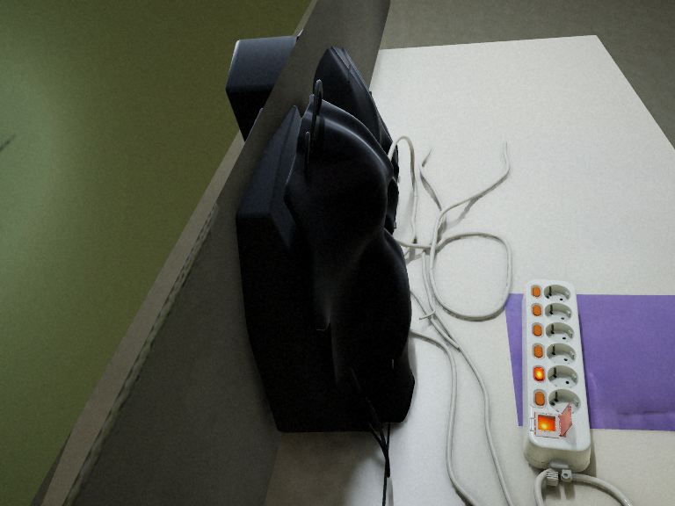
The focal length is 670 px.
In this image, the depth of the white power strip at (546, 328) is roughly 38.0 in.
The distance between the camera and the light grey cable at (498, 472) comes out to 32.6 in.
As the crow flies, the black backpack at (340, 371) to the white power strip at (546, 328) is 13.6 in.
The actual distance between the surface at (390, 350) and the light grey cable at (498, 472) is close to 7.9 in.
The distance between the lens and the black backpack at (340, 371) is 31.4 in.
Of the surface at (182, 293) and the surface at (325, 410), the one farther from the camera is the surface at (325, 410).
Depth-wise, of the surface at (174, 364) and the surface at (539, 281), the nearer is the surface at (174, 364).
The surface at (545, 423) and the surface at (182, 293) are 20.3 in apart.
